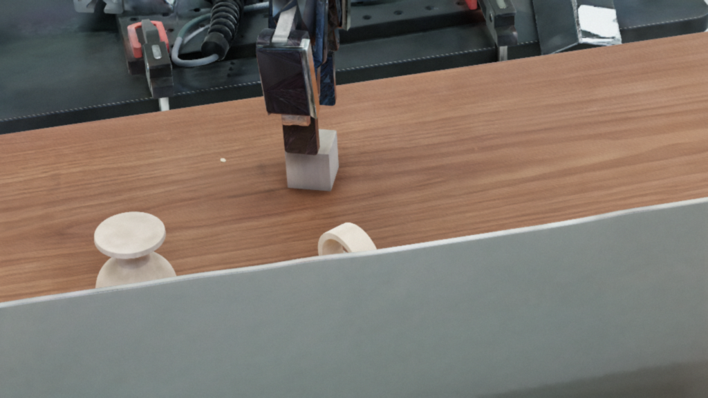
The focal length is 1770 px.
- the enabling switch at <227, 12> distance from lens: 134.6 centimeters
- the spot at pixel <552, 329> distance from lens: 90.6 centimeters
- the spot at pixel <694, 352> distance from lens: 95.3 centimeters
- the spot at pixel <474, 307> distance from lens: 87.7 centimeters
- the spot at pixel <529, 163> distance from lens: 115.9 centimeters
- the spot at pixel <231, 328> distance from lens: 84.9 centimeters
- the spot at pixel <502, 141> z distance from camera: 118.1 centimeters
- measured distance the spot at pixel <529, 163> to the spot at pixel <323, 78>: 14.7 centimeters
